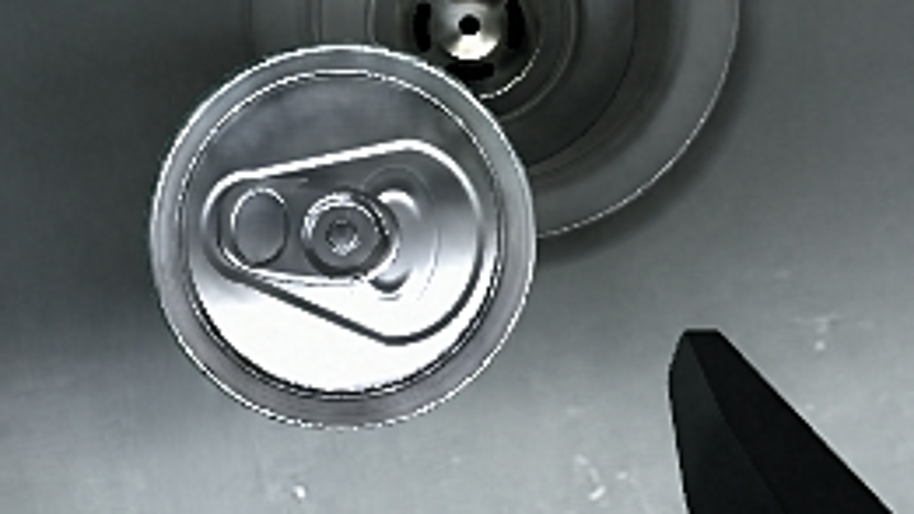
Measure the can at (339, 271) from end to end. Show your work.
Physical size: about 5.4 cm
Opposite edges: (339, 38), (339, 429)
Apparent size = 429 - 38 = 391 px
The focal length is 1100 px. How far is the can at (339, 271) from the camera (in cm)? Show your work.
Distance = focal length * physical size / apparent size = 1100 * 5.4 / 391 = 15.2 cm
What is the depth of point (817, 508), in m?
0.11
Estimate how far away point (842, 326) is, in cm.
25.4
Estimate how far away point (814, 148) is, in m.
0.25
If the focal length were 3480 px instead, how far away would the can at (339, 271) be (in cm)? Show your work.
Distance = focal length * physical size / apparent size = 3480 * 5.4 / 391 = 48.1 cm
